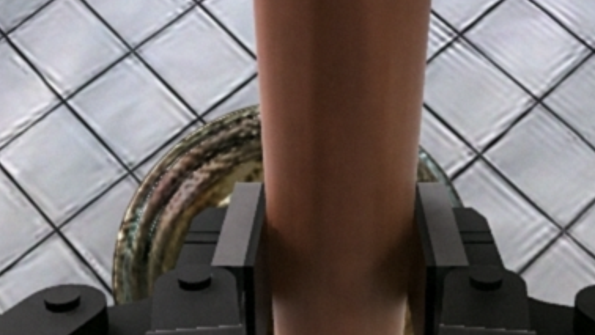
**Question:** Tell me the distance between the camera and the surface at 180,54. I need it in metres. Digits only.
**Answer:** 0.443

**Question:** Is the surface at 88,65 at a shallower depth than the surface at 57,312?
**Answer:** No

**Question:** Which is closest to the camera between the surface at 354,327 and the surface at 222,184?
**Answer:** surface at 354,327

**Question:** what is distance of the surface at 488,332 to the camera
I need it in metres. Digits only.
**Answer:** 0.120

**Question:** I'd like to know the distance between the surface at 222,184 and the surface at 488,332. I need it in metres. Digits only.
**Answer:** 0.277

